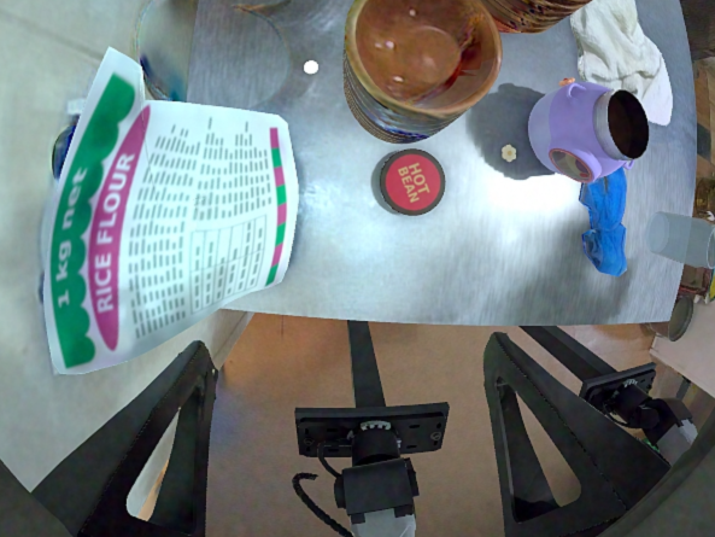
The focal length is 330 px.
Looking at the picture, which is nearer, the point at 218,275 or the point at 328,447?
the point at 218,275

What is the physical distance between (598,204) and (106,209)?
1.679 ft

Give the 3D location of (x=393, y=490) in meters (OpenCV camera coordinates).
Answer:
(0.036, 0.219, 0.275)

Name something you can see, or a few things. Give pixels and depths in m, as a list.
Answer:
- rice flour bag (185, 243): 0.207 m
- brown bowl (408, 39): 0.207 m
- blue cloth (607, 210): 0.356 m
- red round lid (404, 175): 0.333 m
- small clear cup (699, 235): 0.272 m
- purple container (572, 140): 0.255 m

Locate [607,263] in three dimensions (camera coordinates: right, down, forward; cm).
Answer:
(35.3, -0.5, 37.6)

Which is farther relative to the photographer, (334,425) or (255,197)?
(334,425)

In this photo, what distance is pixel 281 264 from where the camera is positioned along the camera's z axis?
0.33m

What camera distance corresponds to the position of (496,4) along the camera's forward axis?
0.24m

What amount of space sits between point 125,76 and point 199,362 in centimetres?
15.0

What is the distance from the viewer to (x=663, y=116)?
1.064 feet

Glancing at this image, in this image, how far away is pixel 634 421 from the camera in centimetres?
36.0

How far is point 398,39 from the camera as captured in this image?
8.14 inches

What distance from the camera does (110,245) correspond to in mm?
161

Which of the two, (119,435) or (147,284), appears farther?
(147,284)

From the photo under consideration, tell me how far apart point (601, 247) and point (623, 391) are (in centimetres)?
27.8

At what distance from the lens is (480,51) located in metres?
0.20

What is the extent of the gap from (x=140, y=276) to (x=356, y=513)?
28.1 centimetres

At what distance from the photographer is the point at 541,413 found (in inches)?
2.67
